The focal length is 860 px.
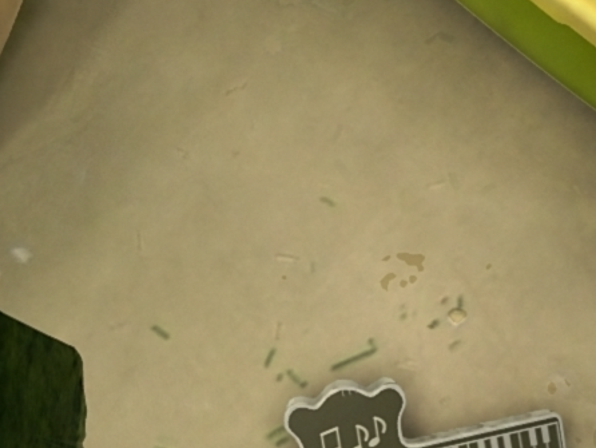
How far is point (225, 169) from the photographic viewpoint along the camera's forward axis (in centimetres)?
34.5

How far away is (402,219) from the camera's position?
334 mm

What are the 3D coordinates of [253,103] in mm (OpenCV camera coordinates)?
(-18, -48, 353)

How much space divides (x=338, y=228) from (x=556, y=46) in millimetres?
106

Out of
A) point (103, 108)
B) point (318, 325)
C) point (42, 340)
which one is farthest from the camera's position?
point (103, 108)

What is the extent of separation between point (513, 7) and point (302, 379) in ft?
0.52

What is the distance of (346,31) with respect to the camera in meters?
0.36

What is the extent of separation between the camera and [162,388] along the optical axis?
1.050 feet

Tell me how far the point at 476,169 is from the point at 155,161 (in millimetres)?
127

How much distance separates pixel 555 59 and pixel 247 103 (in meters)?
0.12

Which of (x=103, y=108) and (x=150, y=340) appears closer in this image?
(x=150, y=340)

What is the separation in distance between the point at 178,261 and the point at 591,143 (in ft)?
0.56

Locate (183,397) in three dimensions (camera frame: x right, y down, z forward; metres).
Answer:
(-0.042, 0.064, 0.319)

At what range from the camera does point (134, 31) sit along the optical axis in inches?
14.41

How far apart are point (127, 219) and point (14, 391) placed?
26.3cm

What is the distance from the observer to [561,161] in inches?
13.27

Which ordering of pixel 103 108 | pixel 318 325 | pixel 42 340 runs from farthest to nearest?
pixel 103 108
pixel 318 325
pixel 42 340

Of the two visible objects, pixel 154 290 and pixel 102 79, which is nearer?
pixel 154 290

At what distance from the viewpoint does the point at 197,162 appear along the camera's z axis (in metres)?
0.35

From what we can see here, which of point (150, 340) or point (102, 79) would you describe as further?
point (102, 79)

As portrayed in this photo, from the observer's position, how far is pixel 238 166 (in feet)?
1.13

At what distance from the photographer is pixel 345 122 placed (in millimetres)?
348

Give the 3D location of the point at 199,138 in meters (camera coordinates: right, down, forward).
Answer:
(-0.039, -0.034, 0.350)
